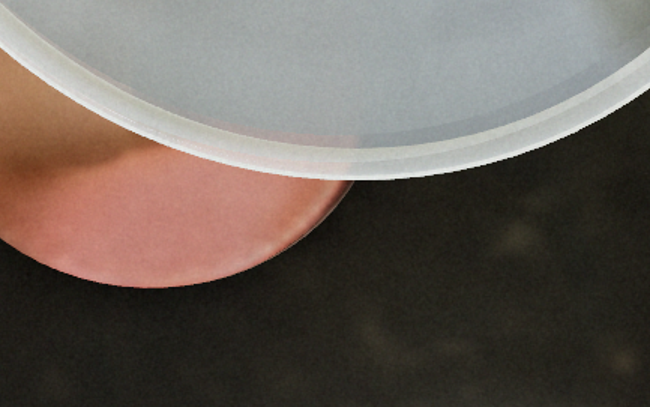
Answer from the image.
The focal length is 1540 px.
In the real scene, the spot at [132, 215] and the spot at [114, 188] are separated by 0.004 m, point to point.
The distance from the camera to the spot at [251, 250] is 0.197 m.
The camera sees the spot at [114, 188] at a depth of 0.193 m.
